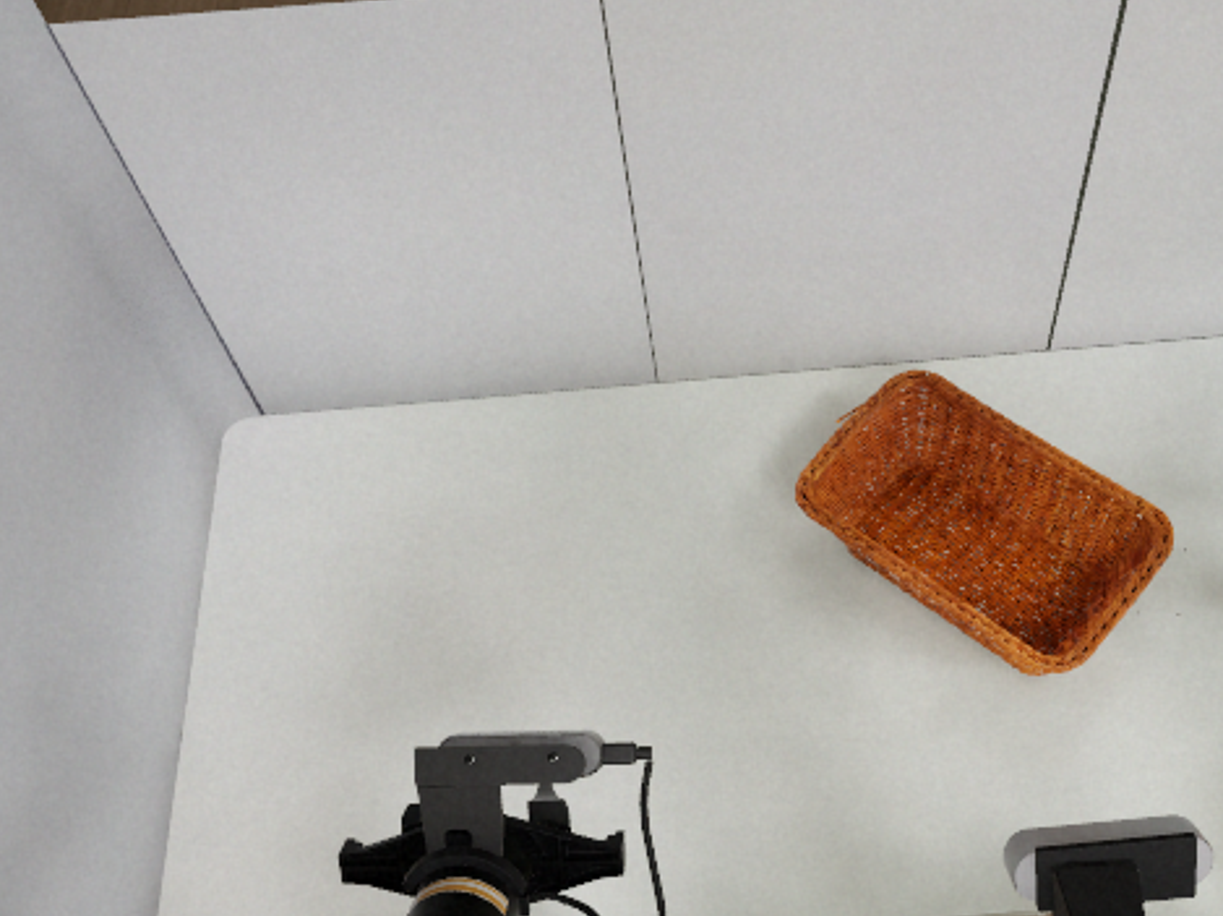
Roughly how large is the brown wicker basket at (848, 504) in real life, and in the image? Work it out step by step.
Actual size ~ 31.1 cm
Edges: (835, 420), (1126, 614)
Size in pixels = sqrt((1126 - 835)**2 + (614 - 420)**2) = 350 px
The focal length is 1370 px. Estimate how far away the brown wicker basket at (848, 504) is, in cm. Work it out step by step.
Depth = focal length * actual size / size in pixels = 1370 * 31.1 / 350 = 121.7 cm
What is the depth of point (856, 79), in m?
1.09
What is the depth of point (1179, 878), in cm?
59.8
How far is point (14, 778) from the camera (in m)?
0.94
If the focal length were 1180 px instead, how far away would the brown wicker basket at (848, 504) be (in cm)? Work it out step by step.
Depth = focal length * actual size / size in pixels = 1180 * 31.1 / 350 = 104.9 cm
